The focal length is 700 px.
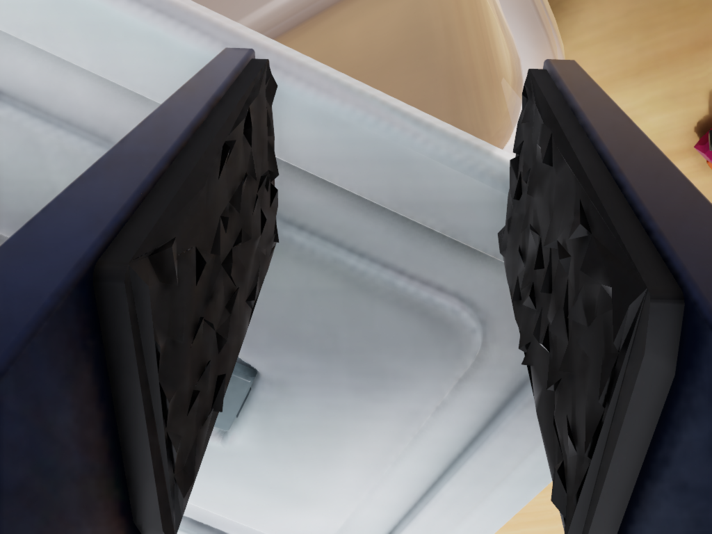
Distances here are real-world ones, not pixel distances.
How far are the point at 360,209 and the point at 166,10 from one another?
5.7cm

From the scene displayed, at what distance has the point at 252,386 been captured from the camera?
0.20 metres

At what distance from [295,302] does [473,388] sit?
0.05 m

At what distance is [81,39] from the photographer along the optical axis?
0.14 metres

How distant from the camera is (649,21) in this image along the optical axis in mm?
282

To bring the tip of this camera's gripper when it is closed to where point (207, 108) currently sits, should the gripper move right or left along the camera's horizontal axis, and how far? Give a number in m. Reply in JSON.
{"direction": "left", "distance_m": 0.019}

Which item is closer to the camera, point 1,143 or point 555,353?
point 555,353

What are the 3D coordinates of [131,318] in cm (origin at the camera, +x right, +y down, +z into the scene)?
(-1.4, 0.3, 4.4)

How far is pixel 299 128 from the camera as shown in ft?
0.47

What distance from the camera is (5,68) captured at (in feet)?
0.50

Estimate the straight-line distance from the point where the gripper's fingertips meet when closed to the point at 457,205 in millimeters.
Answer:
58

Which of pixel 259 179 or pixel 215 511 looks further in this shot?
pixel 215 511

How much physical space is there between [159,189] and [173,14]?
0.10 metres

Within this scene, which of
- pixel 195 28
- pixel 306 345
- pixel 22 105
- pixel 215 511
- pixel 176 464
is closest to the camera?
pixel 176 464

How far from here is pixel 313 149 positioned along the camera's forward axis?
0.14 m

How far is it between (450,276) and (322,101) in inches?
2.07

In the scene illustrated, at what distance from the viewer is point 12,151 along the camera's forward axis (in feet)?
0.53

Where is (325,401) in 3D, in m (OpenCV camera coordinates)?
(-0.009, 0.037, 0.194)

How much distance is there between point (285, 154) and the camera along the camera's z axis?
147 mm

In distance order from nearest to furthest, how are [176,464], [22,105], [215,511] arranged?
[176,464], [22,105], [215,511]

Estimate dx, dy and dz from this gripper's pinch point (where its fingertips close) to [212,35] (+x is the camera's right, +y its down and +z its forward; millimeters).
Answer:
(-33, -31, 45)

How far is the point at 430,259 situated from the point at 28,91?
3.83 inches

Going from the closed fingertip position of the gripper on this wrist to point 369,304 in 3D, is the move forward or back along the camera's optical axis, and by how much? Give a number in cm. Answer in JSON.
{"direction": "forward", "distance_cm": 7.9}

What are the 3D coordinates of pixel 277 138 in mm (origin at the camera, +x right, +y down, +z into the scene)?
(-16, -26, 145)

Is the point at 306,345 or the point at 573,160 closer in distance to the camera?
the point at 573,160

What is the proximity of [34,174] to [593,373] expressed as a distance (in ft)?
0.49

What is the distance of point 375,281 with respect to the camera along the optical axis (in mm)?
165
